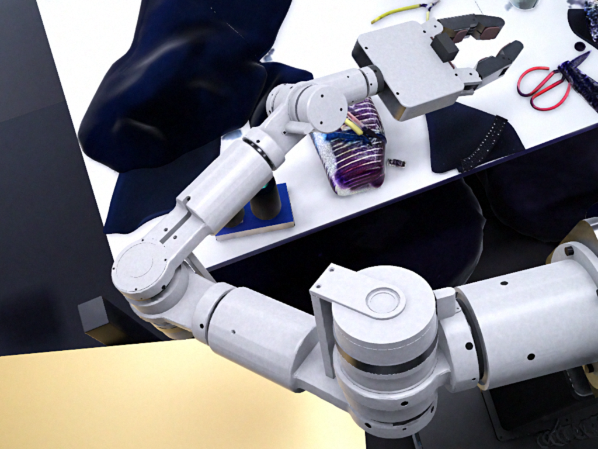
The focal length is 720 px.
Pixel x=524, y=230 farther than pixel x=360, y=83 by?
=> 0.94 metres
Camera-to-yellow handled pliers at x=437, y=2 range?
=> 1.51 metres
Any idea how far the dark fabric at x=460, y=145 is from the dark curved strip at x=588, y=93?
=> 0.29 metres
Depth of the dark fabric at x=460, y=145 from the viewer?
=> 1.39 metres
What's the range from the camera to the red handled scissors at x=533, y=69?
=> 1.45 metres
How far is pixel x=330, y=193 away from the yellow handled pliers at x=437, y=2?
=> 0.49 metres
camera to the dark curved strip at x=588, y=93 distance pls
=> 1.42 metres
